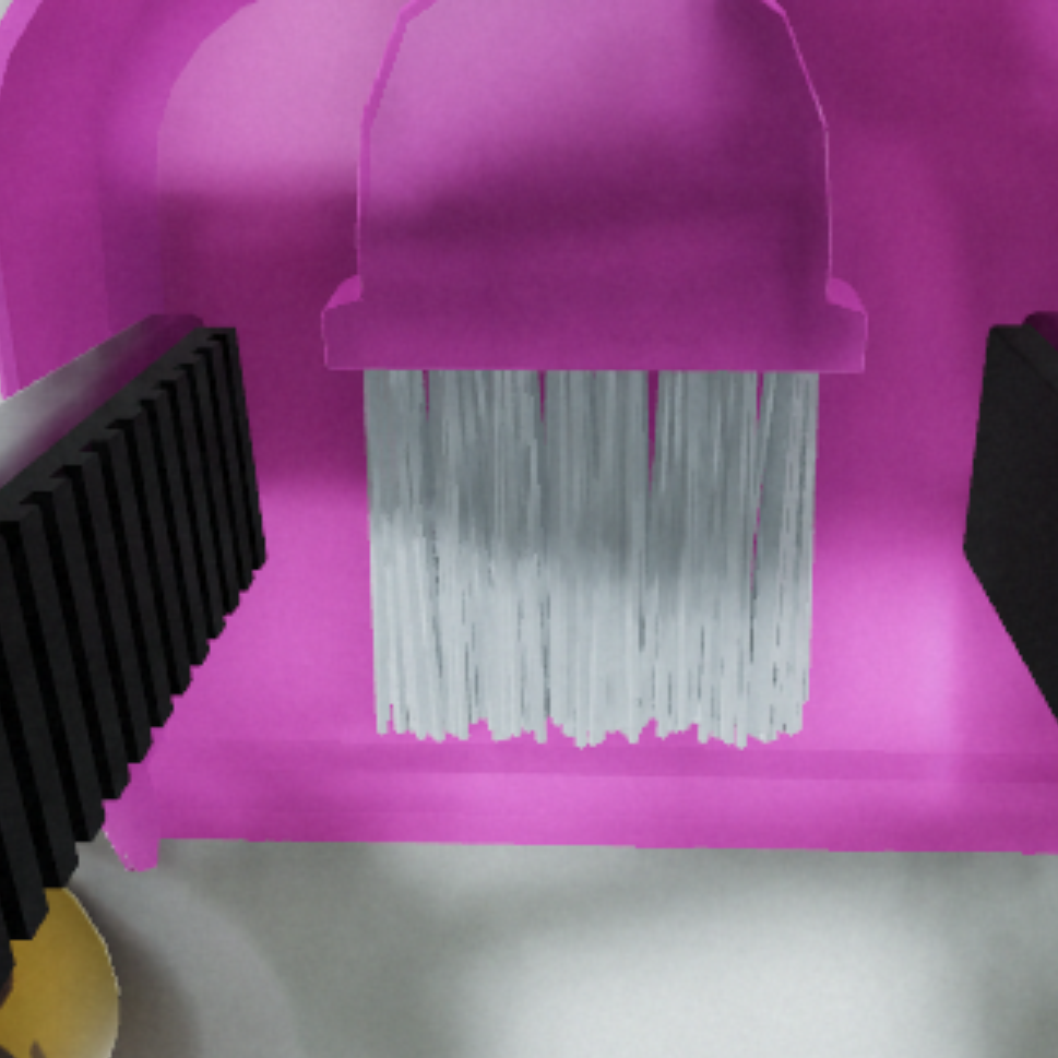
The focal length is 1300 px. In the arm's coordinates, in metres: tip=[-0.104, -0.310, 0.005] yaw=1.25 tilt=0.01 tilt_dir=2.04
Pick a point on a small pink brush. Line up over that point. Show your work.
Small pink brush: at (506, 250)
Going straight down, the gripper lands at: (616, 371)
Error right in the image ≈ -0.010 m
Error up in the image ≈ 0.012 m
Image right, in the arm's axes = (cos(yaw), sin(yaw)) = (cos(1.25), sin(1.25)) = (0.315, 0.949)
Image up, in the arm's axes = (-sin(yaw), cos(yaw)) = (-0.949, 0.315)
Move = error right × image right + error up × image up = -0.010 × (0.315, 0.949) + 0.012 × (-0.949, 0.315) = (-0.015, -0.006) m
Goal = tip + move = (-0.104, -0.310) + (-0.015, -0.006) = (-0.119, -0.316) m
Distance to move = √((-0.015)² + (-0.006)²) = 0.016 m
Lined up before moving (within 0.02 m)? 0.016 < 0.02, so yes
